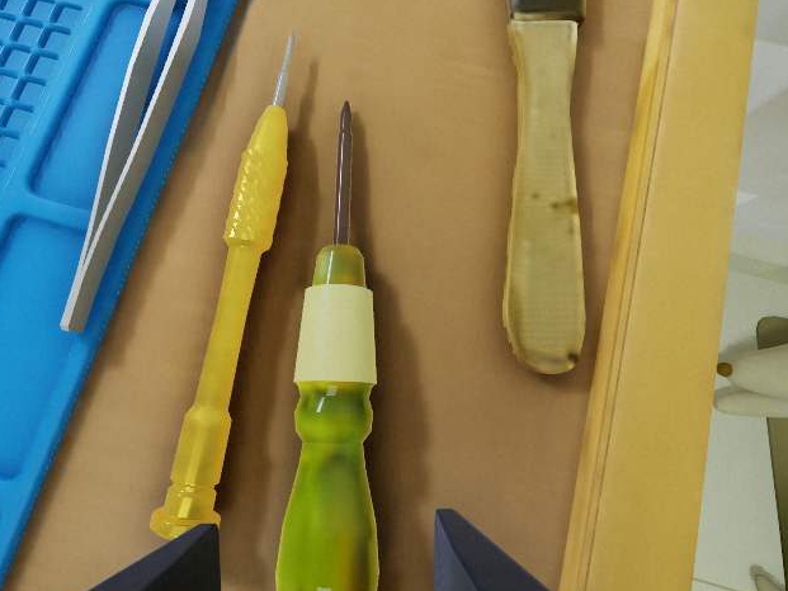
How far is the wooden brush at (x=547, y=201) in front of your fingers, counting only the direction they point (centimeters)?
4.6

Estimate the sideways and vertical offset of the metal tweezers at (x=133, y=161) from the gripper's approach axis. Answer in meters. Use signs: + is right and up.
(-0.047, 0.061)

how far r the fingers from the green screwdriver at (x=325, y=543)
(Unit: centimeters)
1.1

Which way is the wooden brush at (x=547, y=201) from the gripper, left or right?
right

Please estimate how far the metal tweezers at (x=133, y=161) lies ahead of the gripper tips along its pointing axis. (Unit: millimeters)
46

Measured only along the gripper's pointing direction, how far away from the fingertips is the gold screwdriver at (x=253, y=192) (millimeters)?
41

